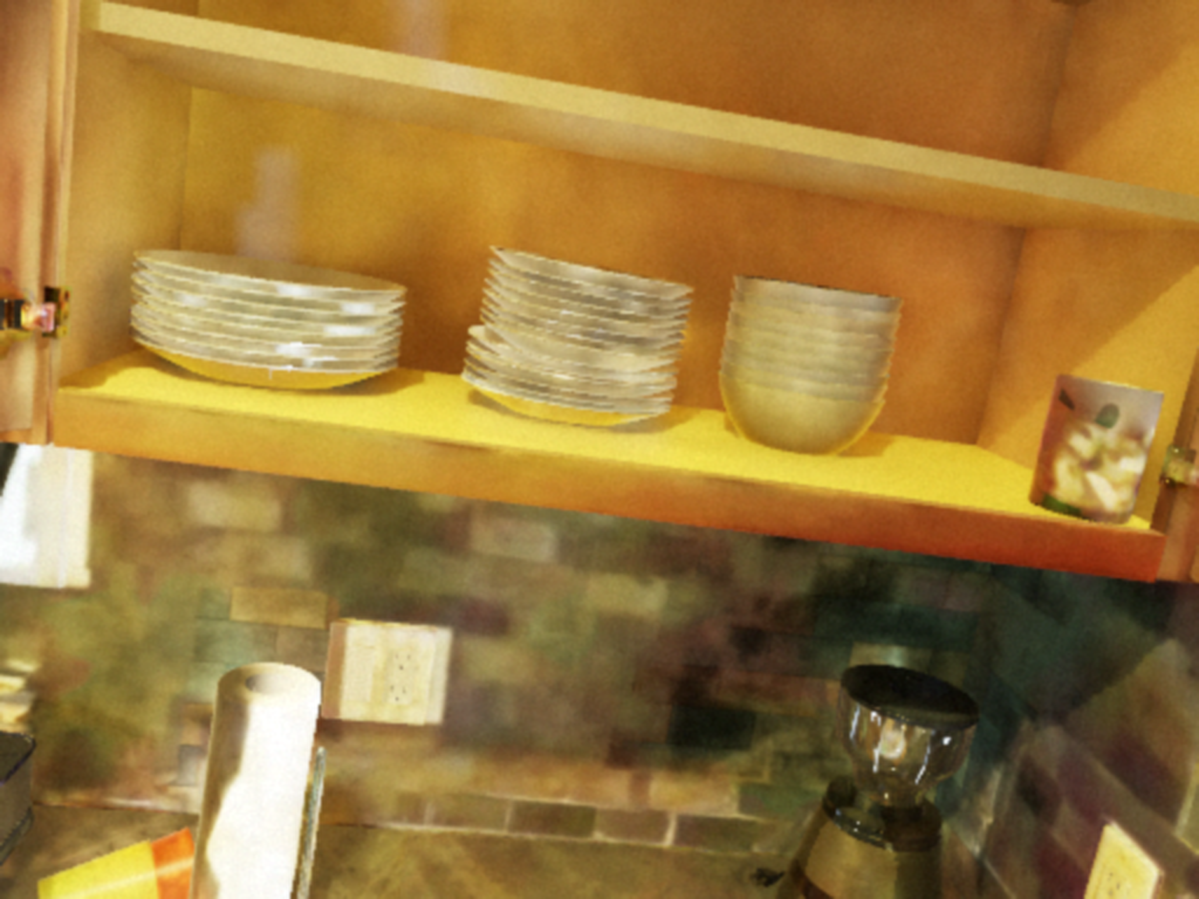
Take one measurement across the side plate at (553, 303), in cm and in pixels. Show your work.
Actual size ≈ 16.3 cm
Opposite edges: (494, 288), (678, 322)
Apparent size = √((678 − 494)² + (322 − 288)²) = 187 px
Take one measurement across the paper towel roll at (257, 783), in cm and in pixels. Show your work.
Actual size ≈ 8.2 cm
Opposite edges: (206, 777), (304, 790)
Apparent size = √((304 − 206)² + (790 − 777)²) = 99 px
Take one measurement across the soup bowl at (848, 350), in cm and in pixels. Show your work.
Actual size ≈ 14.8 cm
Opposite edges: (726, 332), (890, 358)
Apparent size = √((890 − 726)² + (358 − 332)²) = 166 px
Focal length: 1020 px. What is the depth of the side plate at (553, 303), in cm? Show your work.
Depth = focal length × actual size ÷ apparent size = 1020 × 16.3 ÷ 187 = 88.9 cm
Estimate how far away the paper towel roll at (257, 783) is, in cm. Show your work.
Depth = focal length × actual size ÷ apparent size = 1020 × 8.2 ÷ 99 = 84.5 cm
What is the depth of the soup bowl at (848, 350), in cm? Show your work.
Depth = focal length × actual size ÷ apparent size = 1020 × 14.8 ÷ 166 = 90.9 cm
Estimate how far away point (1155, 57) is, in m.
0.935
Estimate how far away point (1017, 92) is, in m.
1.085
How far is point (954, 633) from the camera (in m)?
1.221
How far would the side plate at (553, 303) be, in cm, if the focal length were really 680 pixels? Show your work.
Depth = focal length × actual size ÷ apparent size = 680 × 16.3 ÷ 187 = 59.3 cm
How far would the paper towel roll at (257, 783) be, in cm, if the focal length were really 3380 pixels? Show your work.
Depth = focal length × actual size ÷ apparent size = 3380 × 8.2 ÷ 99 = 280.0 cm
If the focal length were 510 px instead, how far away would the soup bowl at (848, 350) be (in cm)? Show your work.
Depth = focal length × actual size ÷ apparent size = 510 × 14.8 ÷ 166 = 45.5 cm
